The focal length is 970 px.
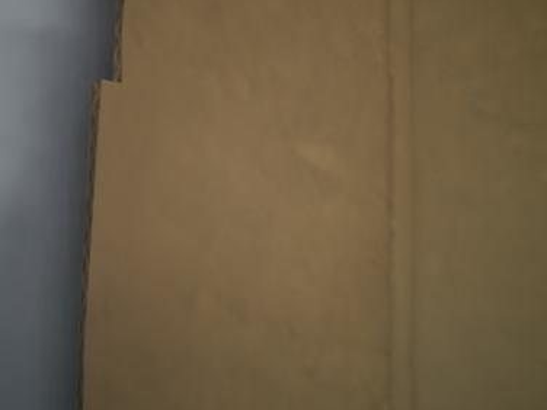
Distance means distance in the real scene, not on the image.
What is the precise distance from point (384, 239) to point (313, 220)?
1.4 cm

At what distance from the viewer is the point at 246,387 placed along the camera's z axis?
0.390ft

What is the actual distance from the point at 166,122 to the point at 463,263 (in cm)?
5.3

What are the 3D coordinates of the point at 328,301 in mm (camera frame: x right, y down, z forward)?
(7, 13, 130)

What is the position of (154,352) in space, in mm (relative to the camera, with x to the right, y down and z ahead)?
(-13, 17, 110)

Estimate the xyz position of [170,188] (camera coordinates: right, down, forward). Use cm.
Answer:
(-1.2, -0.2, 11.4)

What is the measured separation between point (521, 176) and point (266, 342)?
5.2 cm

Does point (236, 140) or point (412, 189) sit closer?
point (236, 140)

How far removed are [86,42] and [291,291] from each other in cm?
4.4

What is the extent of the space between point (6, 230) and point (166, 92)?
0.029 meters

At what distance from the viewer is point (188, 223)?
116 mm

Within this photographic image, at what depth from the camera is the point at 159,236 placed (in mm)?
112

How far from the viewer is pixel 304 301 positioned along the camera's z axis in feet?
0.417

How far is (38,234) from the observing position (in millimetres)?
126

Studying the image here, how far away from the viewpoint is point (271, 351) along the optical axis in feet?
0.401

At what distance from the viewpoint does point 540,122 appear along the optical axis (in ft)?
0.497

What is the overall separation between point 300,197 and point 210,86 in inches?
0.77

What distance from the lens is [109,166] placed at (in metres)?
0.109

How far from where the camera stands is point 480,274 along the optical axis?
14.4cm

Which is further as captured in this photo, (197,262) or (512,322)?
(512,322)

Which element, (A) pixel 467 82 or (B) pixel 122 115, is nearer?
(B) pixel 122 115
